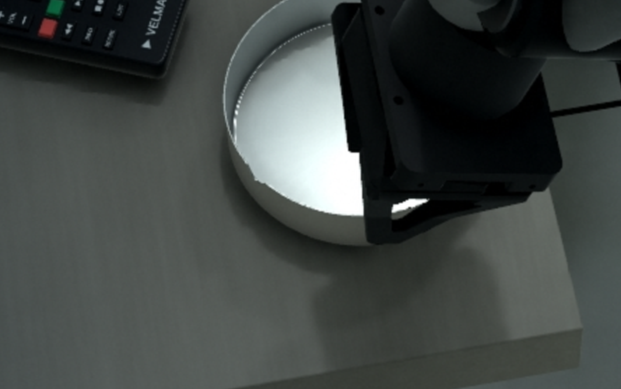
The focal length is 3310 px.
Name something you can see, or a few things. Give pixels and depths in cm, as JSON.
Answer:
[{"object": "black tv remote", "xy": [106, 21], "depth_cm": 140.3}]

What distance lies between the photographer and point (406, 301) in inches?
53.32

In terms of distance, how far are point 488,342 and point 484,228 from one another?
0.053m

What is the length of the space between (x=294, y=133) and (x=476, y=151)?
7.24 inches

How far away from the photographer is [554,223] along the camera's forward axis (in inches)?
53.94

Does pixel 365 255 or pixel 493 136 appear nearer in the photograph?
pixel 493 136

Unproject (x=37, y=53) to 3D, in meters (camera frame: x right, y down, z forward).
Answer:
(-0.117, -0.060, 1.410)

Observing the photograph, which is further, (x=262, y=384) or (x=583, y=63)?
(x=583, y=63)

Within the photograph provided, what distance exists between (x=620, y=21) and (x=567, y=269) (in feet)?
0.903

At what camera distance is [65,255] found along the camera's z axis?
53.93 inches

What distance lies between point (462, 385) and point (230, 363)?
0.329 feet

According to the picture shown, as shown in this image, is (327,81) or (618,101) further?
(618,101)

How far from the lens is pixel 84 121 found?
1.401m

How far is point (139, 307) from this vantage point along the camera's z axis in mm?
1357

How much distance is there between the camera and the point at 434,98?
4.009 ft

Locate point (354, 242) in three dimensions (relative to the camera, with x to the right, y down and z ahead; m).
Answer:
(0.018, 0.020, 1.363)

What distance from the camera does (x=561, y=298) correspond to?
1353 millimetres

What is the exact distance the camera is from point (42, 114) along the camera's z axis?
1.403 m
